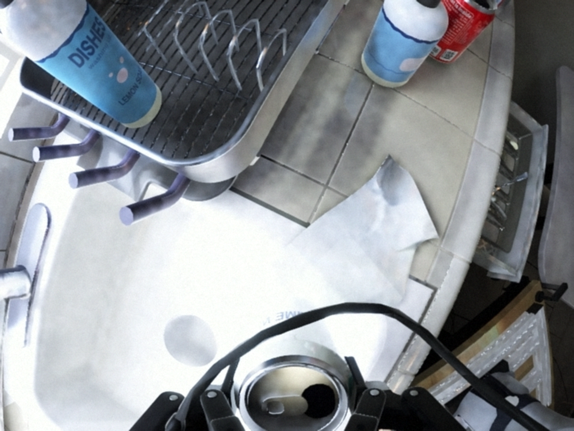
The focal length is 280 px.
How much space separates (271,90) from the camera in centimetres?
18.2

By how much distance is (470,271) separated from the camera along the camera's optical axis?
1199 mm

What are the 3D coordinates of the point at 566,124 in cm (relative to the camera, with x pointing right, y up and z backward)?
(86.2, 28.0, -51.7)

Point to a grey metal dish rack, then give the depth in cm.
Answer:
[248,144], 19.8 cm

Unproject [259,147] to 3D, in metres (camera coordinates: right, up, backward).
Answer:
(-0.023, 0.058, -0.234)

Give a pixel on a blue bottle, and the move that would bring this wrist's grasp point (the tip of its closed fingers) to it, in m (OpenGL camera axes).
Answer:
[105,80], offset (-0.134, 0.194, 0.008)

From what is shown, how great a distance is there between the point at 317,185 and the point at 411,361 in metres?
0.235

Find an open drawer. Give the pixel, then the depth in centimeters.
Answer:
(488,256), 44.5 centimeters

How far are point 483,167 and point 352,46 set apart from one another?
0.231 metres

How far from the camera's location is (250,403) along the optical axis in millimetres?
118

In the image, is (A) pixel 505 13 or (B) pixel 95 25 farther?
(A) pixel 505 13

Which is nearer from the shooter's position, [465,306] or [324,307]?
[324,307]

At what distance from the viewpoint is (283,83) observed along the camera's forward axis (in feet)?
0.662

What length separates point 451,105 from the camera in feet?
0.996

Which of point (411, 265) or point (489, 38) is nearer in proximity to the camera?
point (411, 265)

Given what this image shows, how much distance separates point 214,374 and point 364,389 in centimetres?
8.5

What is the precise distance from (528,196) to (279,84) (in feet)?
2.073

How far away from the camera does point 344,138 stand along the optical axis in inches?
11.78

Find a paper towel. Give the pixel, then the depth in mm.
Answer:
(359, 260), 285 mm

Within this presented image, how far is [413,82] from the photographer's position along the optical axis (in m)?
0.305

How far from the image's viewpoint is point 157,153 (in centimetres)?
17.5
